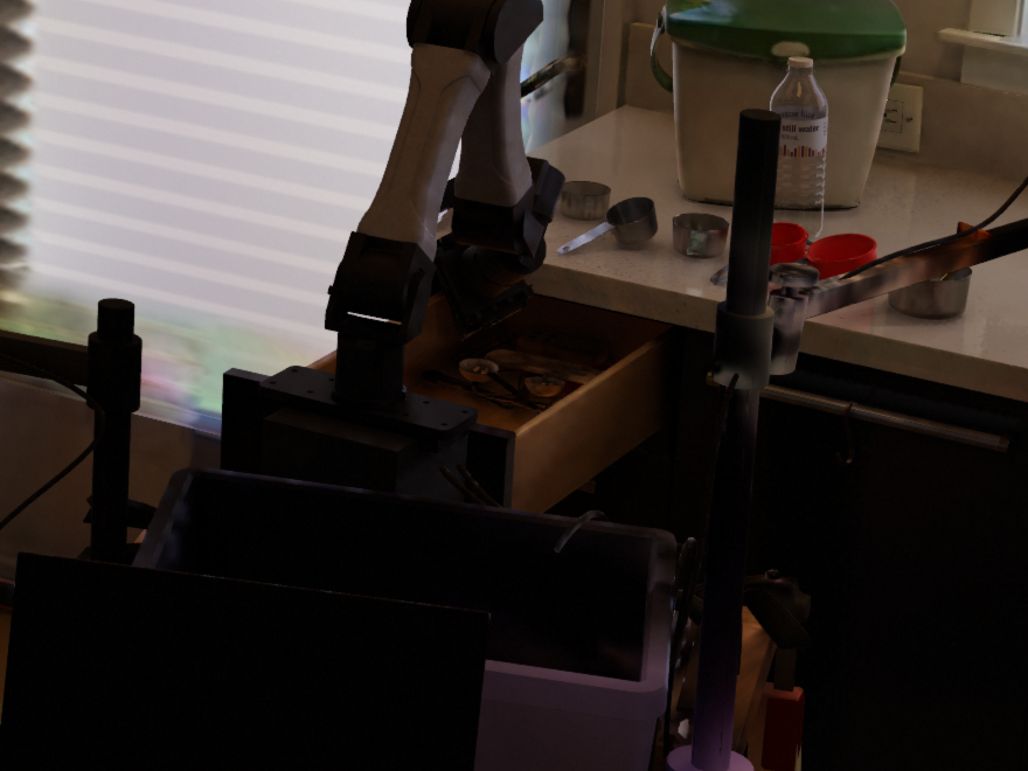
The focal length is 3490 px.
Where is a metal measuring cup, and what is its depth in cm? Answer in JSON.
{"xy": [689, 231], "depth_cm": 372.1}
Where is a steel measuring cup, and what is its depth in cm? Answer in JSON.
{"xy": [637, 217], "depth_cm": 378.6}
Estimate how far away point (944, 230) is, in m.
3.898
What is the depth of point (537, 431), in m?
3.417
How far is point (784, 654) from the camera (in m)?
3.180
